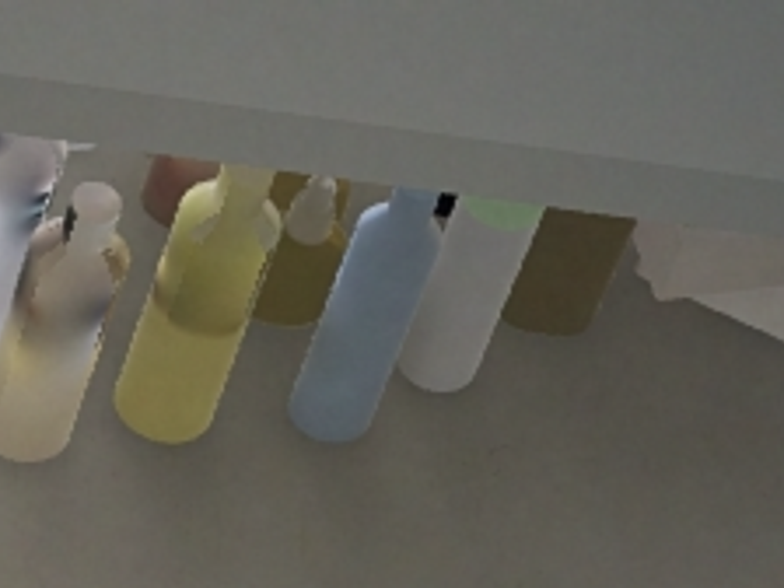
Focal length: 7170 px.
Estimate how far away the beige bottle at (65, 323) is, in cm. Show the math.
Actual size: about 5.5 cm
Edges: (10, 305), (104, 337)
Size in pixels = sqrt((104 - 10)^2 + (337 - 305)^2) = 99 px
Depth = focal length * actual size / size in pixels = 7170 * 5.5 / 99 = 398.3 cm
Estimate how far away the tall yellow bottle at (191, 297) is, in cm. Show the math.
Actual size: about 5.7 cm
Edges: (152, 283), (248, 317)
Size in pixels = sqrt((248 - 152)^2 + (317 - 283)^2) = 102 px
Depth = focal length * actual size / size in pixels = 7170 * 5.7 / 102 = 400.7 cm
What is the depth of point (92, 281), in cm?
391.4
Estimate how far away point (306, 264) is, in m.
4.089
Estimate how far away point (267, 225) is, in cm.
393.7
